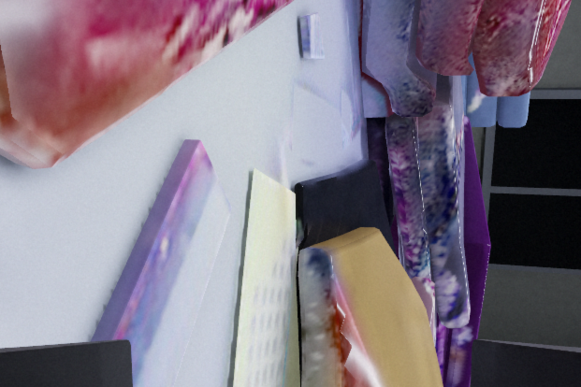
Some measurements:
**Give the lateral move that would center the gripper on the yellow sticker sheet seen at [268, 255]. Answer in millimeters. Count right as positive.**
-25

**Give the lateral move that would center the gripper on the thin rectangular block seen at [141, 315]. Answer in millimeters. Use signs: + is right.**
-51

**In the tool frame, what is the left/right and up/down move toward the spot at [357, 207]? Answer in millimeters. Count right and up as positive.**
36, -24

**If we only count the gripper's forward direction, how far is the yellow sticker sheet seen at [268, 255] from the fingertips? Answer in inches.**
6.7

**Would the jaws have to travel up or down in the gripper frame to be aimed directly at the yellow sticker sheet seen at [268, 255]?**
down

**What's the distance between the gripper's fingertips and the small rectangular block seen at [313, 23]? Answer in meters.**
0.270

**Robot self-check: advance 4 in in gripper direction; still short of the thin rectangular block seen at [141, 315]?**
no

